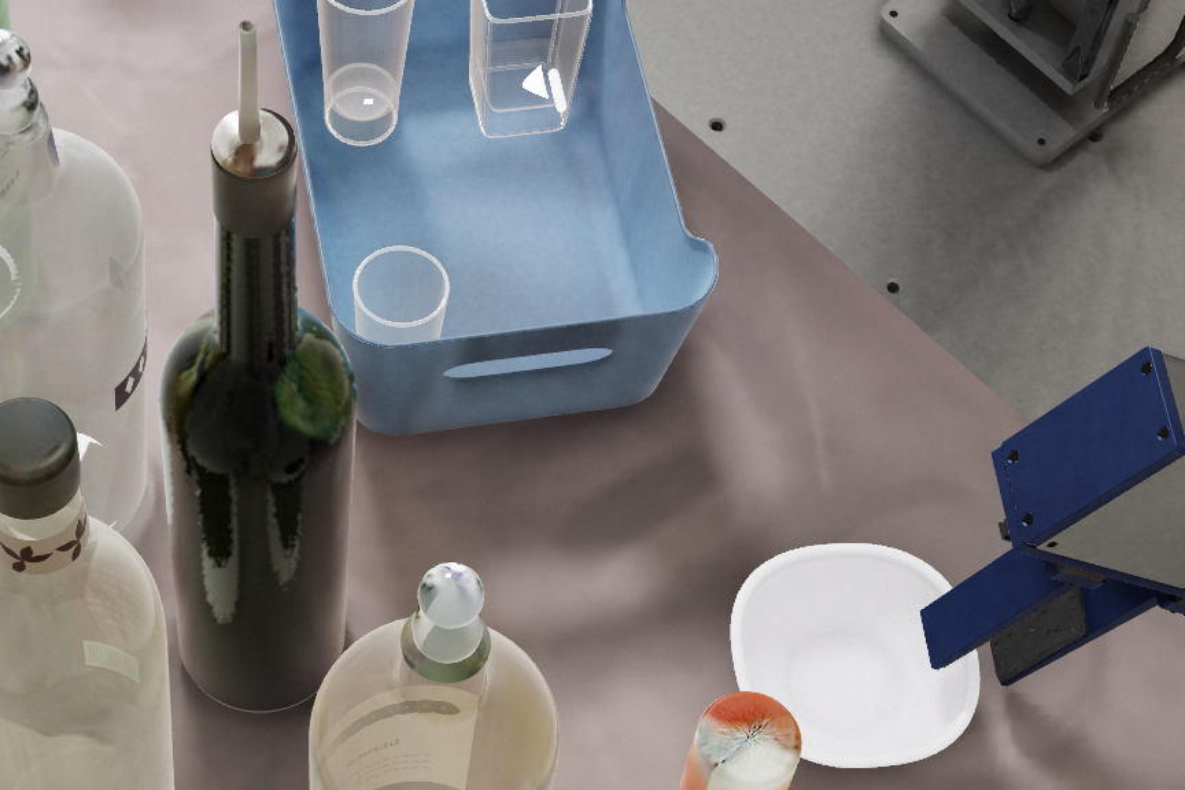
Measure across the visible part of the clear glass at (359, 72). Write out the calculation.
Real size ≈ 3.6 cm
Endpoints: (322, 72), (402, 72)
Size in pixels = 402 - 322 = 80 px
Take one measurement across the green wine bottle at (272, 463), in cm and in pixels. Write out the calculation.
Real size ≈ 6.8 cm
Endpoints: (163, 463), (353, 463)
Size in pixels = 353 - 163 = 190 px
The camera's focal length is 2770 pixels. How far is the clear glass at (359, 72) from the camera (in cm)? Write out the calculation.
Depth = focal length · real size / size in pixels = 2770 · 3.6 / 80 = 124.7 cm
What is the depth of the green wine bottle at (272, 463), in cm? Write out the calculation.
Depth = focal length · real size / size in pixels = 2770 · 6.8 / 190 = 99.1 cm
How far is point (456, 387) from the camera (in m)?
1.16
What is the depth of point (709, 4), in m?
2.03
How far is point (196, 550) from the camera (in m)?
1.03
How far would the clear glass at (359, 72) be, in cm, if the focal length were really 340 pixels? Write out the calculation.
Depth = focal length · real size / size in pixels = 340 · 3.6 / 80 = 15.3 cm
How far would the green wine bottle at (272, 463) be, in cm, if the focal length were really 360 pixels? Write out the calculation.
Depth = focal length · real size / size in pixels = 360 · 6.8 / 190 = 12.9 cm
